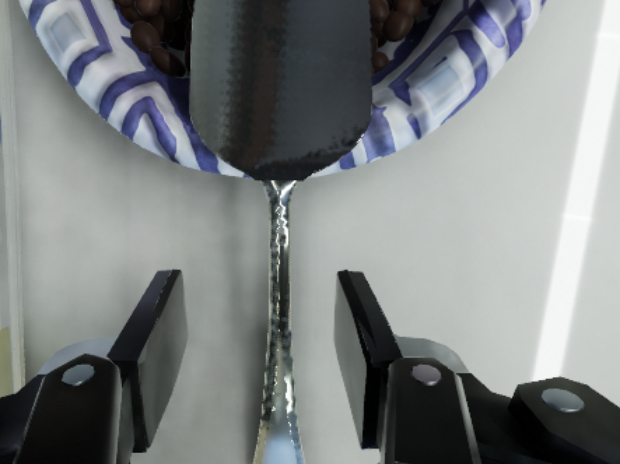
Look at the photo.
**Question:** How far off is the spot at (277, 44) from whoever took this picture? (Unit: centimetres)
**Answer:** around 10.3 cm

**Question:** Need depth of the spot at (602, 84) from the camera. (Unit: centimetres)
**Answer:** around 14.5 cm

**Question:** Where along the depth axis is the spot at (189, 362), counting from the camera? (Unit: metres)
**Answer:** around 0.155 m

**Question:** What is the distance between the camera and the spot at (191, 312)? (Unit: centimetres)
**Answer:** around 15.3 cm

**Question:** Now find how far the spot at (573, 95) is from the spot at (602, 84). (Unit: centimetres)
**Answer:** around 1.0 cm

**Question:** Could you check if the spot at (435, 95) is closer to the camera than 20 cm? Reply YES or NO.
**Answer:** YES

